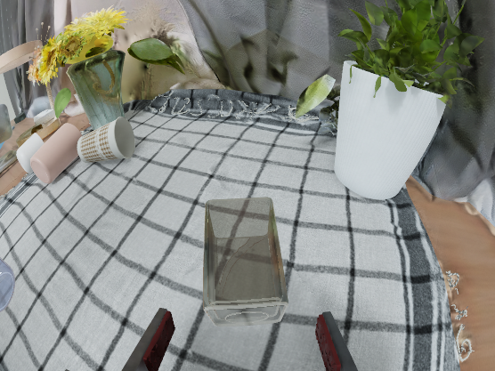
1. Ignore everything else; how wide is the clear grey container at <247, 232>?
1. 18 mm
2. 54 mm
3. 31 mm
2
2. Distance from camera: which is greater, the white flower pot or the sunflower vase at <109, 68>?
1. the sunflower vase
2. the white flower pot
1
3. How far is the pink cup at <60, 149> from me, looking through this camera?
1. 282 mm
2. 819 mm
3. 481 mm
1
